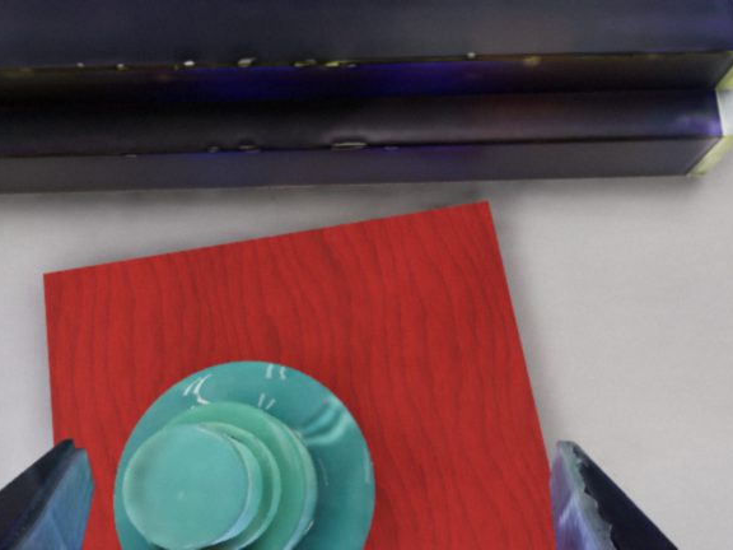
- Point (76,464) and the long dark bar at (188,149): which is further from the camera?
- the long dark bar at (188,149)
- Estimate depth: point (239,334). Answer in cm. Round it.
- roughly 22 cm
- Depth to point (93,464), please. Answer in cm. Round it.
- roughly 21 cm
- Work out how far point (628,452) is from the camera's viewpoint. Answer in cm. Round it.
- roughly 22 cm
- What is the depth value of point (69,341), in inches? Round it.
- roughly 9 in
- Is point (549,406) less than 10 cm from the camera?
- nope
